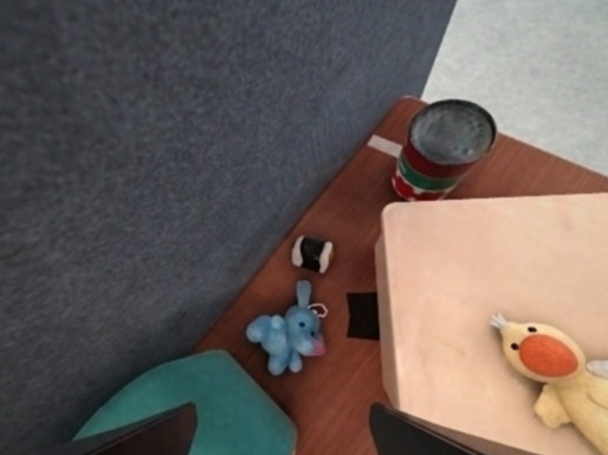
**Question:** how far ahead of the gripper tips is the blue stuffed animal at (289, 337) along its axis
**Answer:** 11.5 cm

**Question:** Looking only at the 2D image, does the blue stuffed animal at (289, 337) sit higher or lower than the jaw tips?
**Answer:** Higher

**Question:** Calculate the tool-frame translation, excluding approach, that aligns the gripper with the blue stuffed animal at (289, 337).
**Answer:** Right: 0.6 cm and down: 5.8 cm

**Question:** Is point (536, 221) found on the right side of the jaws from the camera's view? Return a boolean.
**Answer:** True

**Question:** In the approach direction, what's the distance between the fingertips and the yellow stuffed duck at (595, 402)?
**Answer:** 0.7 cm

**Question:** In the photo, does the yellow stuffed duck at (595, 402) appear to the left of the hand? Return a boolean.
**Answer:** False

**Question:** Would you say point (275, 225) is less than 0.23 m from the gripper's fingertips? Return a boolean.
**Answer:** True

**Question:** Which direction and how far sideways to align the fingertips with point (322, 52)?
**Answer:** Right: 2.4 cm

